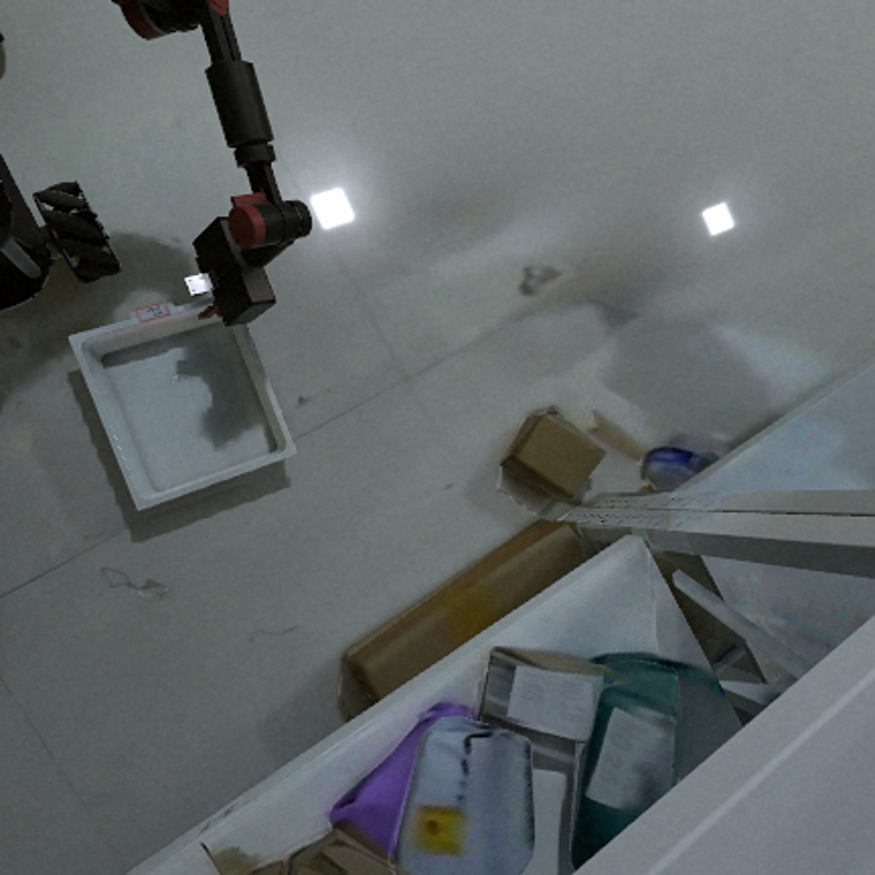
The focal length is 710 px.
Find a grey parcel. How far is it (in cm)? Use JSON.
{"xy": [446, 823], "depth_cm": 87.8}
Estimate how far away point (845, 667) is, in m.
0.528
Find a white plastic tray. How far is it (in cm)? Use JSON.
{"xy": [150, 448], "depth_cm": 120.4}
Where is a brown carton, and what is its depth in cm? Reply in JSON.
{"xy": [572, 695], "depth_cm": 94.4}
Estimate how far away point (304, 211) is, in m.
0.962
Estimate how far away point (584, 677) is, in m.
0.953
